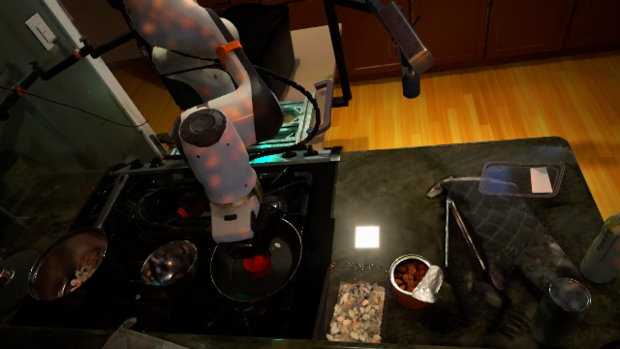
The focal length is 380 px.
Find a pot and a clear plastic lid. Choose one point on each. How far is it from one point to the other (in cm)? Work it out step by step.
Pot: at (68, 255), depth ≈ 92.2 cm
Clear plastic lid: at (535, 186), depth ≈ 83.7 cm
Difference across the image ≈ 109.2 cm
Depth difference = 92.2 − 83.7 = 8.5 cm
Distance = √(difference across the image² + depth difference²) = √(109.2² + 8.5²) = 109.5 cm
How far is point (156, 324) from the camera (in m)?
0.855
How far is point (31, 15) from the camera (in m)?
1.388
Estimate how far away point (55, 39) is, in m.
1.471
